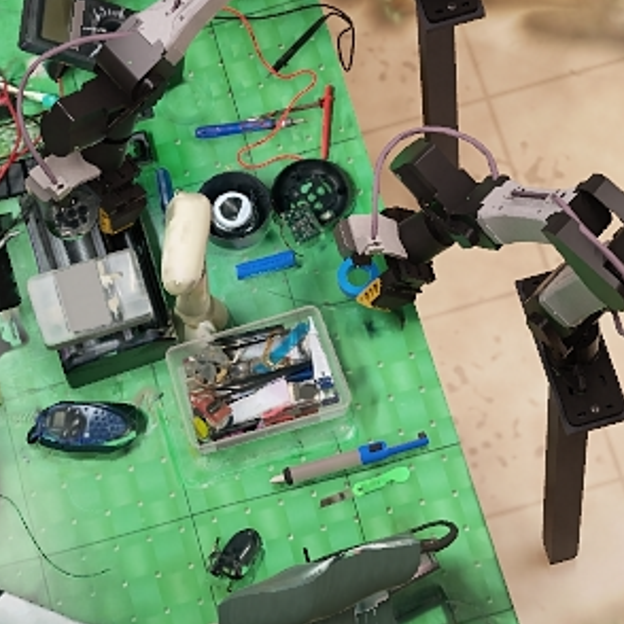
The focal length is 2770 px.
Find out if the clear plastic parts box at (327, 412) is farther than 2m from the camera
A) Yes
B) No
Answer: A)
Find out if the surface at (234, 552) is farther than 1.9m from the camera
A) No
B) Yes
Answer: B)
Find out if the surface at (501, 187) is farther than 8m from the camera
A) Yes
B) No
Answer: B)
Find out if the surface at (561, 465) is farther than 7m from the camera
A) Yes
B) No
Answer: B)
